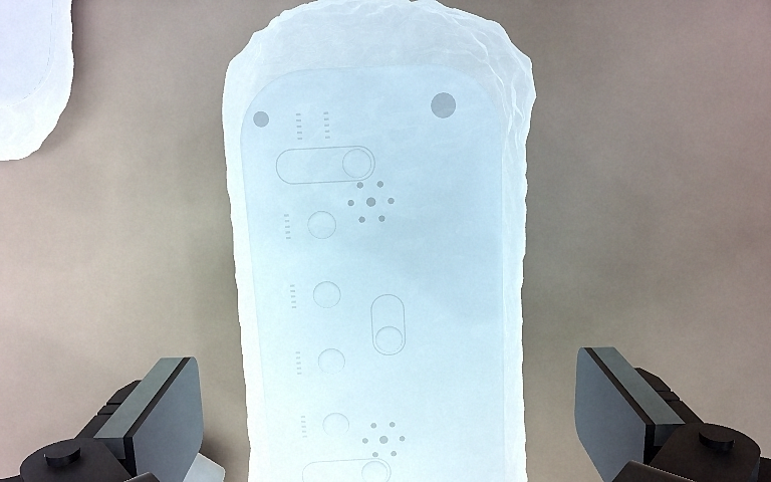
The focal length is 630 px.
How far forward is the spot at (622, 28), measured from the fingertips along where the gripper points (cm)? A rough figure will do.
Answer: 7
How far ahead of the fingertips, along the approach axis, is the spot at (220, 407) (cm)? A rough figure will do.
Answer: 7
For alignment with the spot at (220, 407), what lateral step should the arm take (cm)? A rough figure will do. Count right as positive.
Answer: -6
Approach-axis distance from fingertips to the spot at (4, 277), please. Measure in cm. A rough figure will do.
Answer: 7
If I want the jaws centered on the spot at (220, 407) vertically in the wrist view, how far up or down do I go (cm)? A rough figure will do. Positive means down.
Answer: 4
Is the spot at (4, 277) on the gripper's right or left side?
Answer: left
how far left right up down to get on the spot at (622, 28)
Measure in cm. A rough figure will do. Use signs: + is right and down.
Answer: [8, -9]
